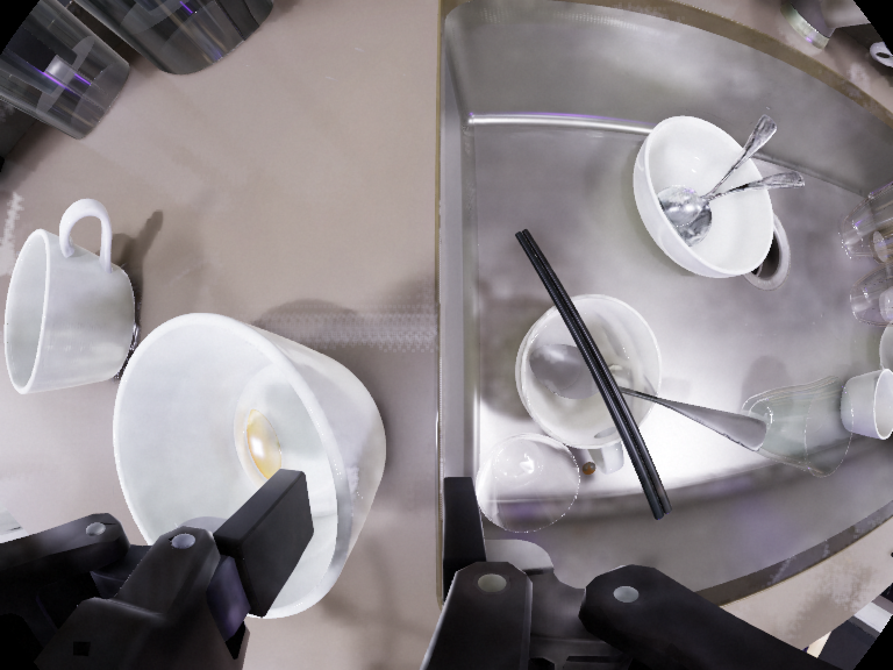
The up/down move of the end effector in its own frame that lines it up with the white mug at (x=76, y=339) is 41mm up.
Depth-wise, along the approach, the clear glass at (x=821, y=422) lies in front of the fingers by 119mm.
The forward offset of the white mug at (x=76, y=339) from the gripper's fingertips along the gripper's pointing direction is 26mm.
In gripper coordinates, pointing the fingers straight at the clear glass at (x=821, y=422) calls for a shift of 383mm right and 47mm down.
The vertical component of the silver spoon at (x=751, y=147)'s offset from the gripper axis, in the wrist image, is 230mm up.
